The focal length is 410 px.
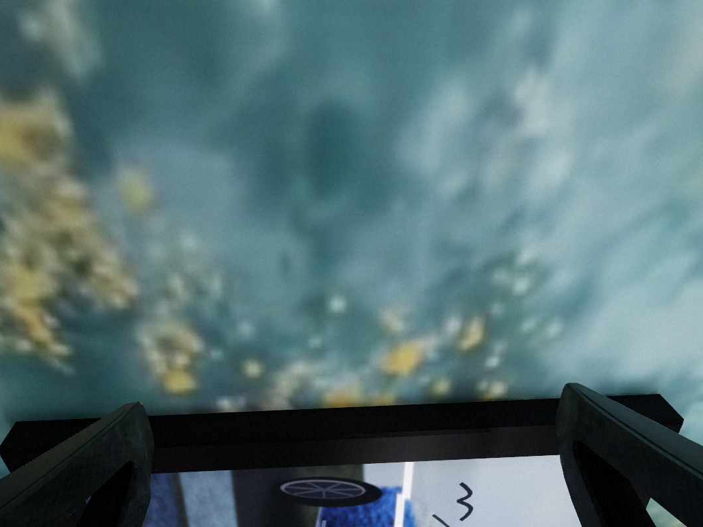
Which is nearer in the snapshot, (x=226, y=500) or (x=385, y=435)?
(x=385, y=435)

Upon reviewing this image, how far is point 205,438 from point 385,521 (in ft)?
0.27

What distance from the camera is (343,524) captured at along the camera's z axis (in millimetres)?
164

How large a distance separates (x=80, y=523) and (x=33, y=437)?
0.08 metres

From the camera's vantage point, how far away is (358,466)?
0.492ft

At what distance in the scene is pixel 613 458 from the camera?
75mm

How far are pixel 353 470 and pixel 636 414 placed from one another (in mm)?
102

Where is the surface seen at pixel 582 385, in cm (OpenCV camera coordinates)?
(5.3, 2.8, 9.2)

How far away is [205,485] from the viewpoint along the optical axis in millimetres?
152

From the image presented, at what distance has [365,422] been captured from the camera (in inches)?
5.43

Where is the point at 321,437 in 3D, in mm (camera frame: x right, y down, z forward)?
(-10, 58, 134)

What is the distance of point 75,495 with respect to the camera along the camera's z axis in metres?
0.07

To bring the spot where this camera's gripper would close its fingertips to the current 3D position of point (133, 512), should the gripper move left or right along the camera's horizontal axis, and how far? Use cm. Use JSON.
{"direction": "left", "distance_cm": 4.6}

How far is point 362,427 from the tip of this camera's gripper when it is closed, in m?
0.05

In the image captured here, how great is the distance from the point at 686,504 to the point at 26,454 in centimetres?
17.3

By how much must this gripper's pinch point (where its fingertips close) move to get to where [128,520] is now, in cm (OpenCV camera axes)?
(-4.6, 1.6, -1.2)

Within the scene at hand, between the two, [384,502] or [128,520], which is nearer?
[128,520]

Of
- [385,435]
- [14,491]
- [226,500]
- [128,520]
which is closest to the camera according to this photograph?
[14,491]

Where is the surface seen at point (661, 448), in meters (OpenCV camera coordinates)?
(0.051, 0.031, 0.066)

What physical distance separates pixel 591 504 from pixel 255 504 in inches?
4.85

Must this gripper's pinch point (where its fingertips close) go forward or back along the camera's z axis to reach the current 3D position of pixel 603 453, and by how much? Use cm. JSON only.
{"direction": "back", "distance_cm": 1.7}

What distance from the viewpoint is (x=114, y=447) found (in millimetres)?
80

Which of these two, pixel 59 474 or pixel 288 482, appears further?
pixel 288 482

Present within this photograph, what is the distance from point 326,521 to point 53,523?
0.12 metres

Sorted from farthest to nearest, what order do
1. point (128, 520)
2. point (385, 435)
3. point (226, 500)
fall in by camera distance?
point (226, 500) > point (385, 435) > point (128, 520)

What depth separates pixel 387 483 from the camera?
0.506 feet

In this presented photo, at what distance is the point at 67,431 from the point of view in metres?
0.14
